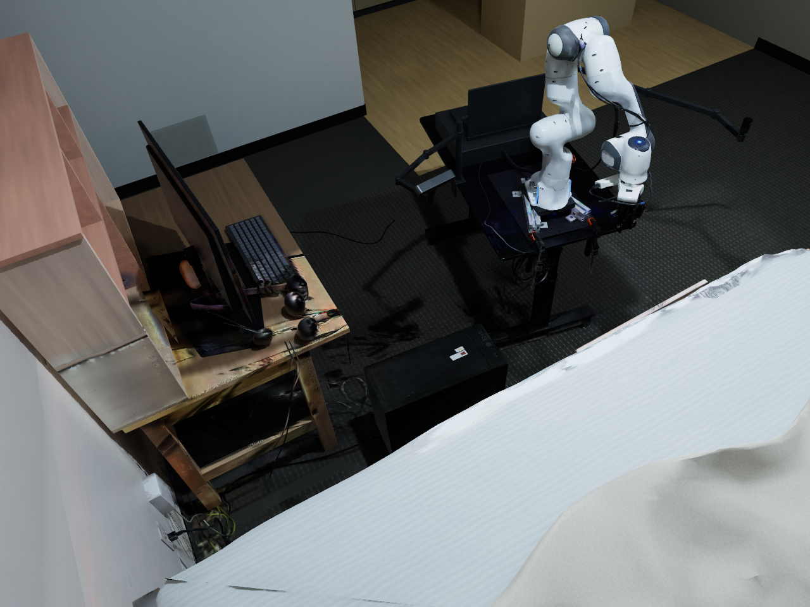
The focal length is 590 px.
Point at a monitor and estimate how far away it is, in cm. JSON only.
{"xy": [212, 246], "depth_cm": 178.1}
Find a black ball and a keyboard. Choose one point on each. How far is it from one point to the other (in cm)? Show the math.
Black ball: pixel (295, 290), depth ≈ 216.0 cm
Keyboard: pixel (267, 260), depth ≈ 234.4 cm
Difference in the image plane ≈ 18.8 cm
Depth difference = 234.4 − 216.0 = 18.4 cm
Total distance = √(difference in the image plane² + depth difference²) = √(18.8² + 18.4²) = 26.3 cm
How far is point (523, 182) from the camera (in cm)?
253.7
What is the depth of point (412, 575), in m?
1.155
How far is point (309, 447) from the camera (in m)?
2.670
